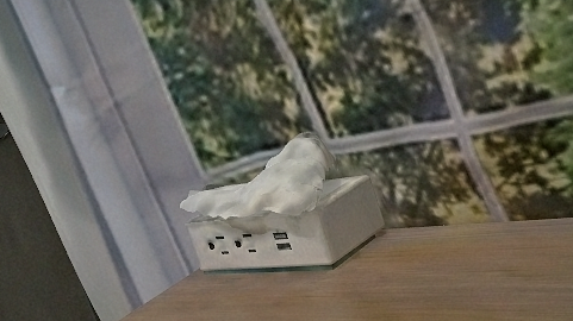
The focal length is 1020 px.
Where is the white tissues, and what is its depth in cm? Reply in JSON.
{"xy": [299, 169], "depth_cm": 73.9}
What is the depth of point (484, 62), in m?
0.659
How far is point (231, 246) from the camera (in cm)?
78.0
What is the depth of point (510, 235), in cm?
66.9
